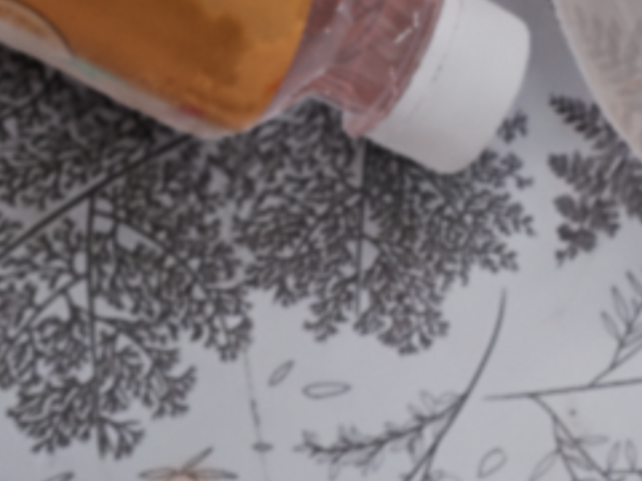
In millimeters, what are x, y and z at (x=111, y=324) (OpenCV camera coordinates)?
(-38, 15, 226)

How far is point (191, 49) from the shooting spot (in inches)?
7.01

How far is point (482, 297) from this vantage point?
24.7 centimetres

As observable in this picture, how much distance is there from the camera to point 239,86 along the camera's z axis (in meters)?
0.18

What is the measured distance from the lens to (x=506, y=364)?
249mm

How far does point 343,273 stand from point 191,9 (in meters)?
0.08

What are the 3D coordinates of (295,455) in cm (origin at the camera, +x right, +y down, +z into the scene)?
(-0.5, 4.2, 23.7)

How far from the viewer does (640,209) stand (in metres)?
0.26

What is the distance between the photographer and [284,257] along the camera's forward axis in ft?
0.77

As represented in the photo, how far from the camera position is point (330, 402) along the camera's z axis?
0.782 ft

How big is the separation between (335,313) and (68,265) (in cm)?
5.0

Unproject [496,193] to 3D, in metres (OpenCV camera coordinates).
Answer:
(0.035, -0.009, 0.247)

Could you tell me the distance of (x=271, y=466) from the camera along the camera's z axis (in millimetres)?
235

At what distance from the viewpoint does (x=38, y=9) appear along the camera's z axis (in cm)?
17.7
